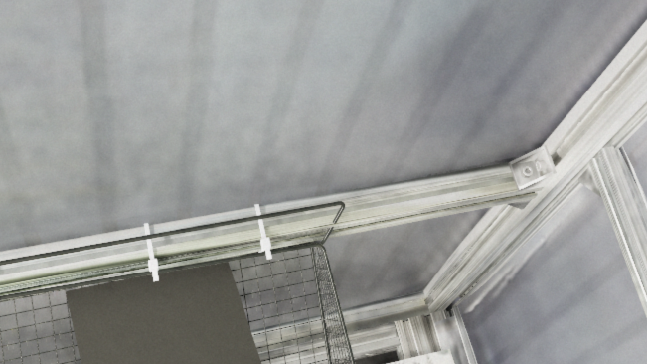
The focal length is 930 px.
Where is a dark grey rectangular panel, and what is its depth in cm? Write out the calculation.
Position in the image: (190, 311)
Edge pixels: (80, 360), (245, 314)
Apparent size = sqrt((245 - 80)**2 + (360 - 314)**2) = 171 px
Actual size ~ 13.9 cm
Distance from the camera = focal length * actual size / apparent size = 930 * 13.9 / 171 = 75.6 cm
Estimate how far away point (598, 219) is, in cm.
83.8
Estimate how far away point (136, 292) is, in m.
0.796
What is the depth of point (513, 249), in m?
0.998
